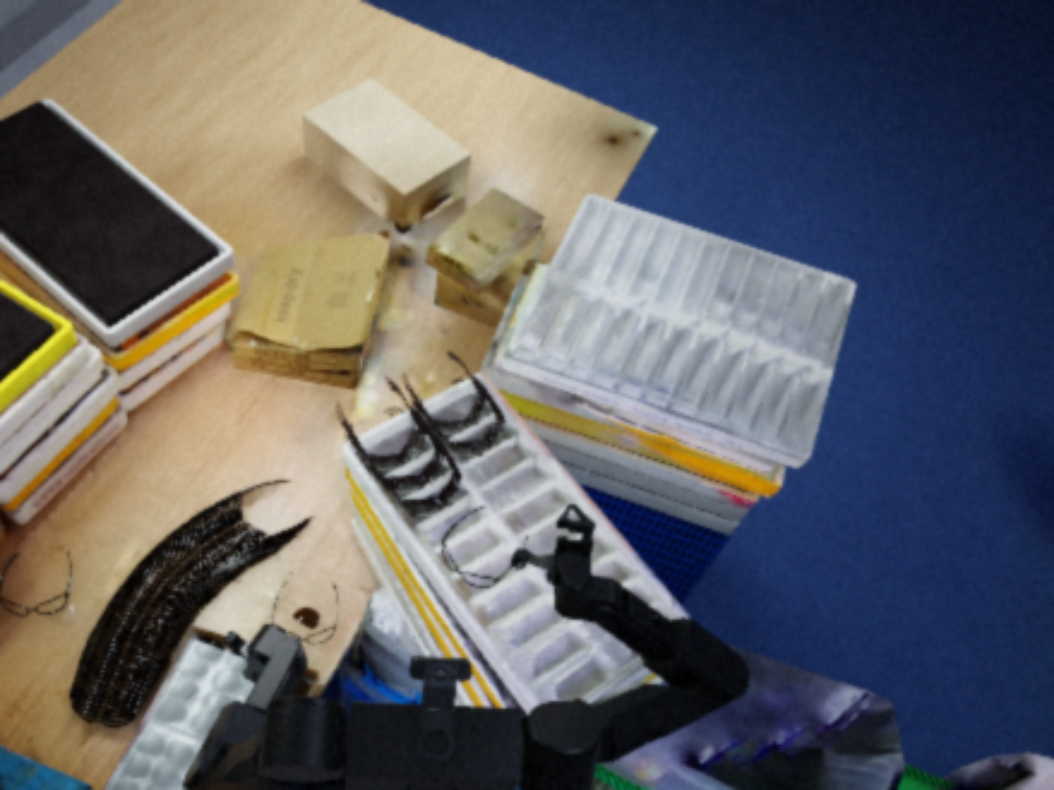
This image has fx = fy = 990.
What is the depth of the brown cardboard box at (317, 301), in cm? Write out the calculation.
Real size ~ 32.0 cm
Opposite edges: (250, 285), (372, 314)
Apparent size = sqrt((372 - 250)**2 + (314 - 285)**2) = 125 px
Depth = focal length * real size / apparent size = 990 * 32.0 / 125 = 253.4 cm
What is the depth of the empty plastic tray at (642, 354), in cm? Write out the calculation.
Real size ~ 69.3 cm
Opposite edges: (543, 280), (831, 376)
Apparent size = sqrt((831 - 543)**2 + (376 - 280)**2) = 304 px
Depth = focal length * real size / apparent size = 990 * 69.3 / 304 = 225.7 cm
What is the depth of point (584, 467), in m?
2.401
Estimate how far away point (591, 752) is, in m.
1.515
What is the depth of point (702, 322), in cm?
227.4
